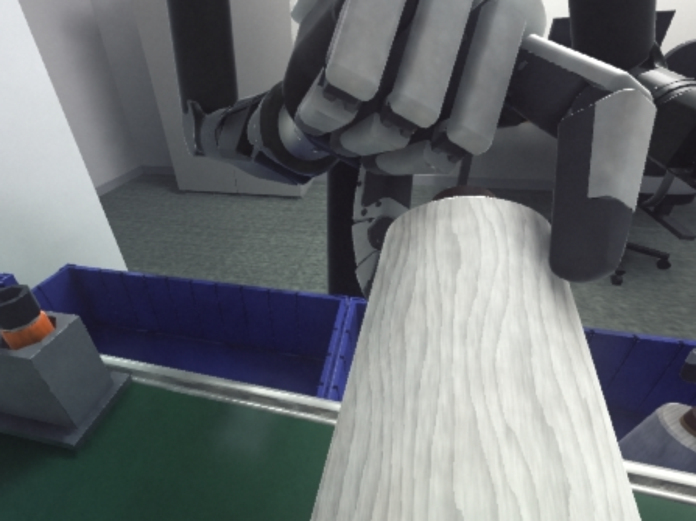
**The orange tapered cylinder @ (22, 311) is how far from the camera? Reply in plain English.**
It's roughly 198 mm from the lens.

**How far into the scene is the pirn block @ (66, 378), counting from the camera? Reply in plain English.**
223 mm or so.

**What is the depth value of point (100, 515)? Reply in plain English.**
Depth: 200 mm.

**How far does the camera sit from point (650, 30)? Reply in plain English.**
Estimated at 468 mm.

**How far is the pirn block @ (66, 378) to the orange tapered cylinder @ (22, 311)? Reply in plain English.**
57 mm

